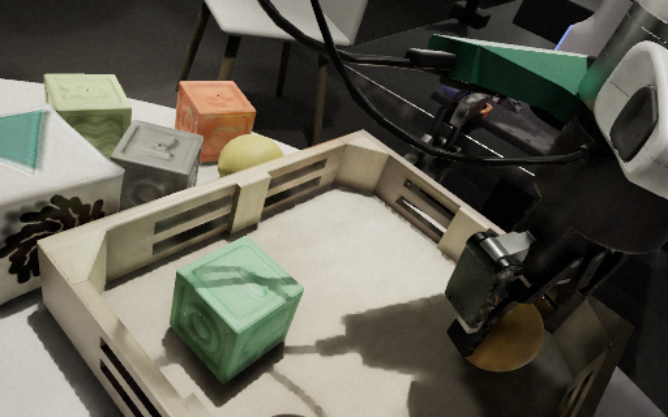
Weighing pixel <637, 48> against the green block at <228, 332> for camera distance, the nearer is pixel <637, 48>.
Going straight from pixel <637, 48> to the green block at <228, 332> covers 234 millimetres.
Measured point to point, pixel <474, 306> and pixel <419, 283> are 128 millimetres apart.
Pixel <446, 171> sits 611 millimetres from the camera.
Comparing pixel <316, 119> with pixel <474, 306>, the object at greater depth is pixel <316, 119>.
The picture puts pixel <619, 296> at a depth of 1761 millimetres.
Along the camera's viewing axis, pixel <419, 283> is 405 millimetres out.
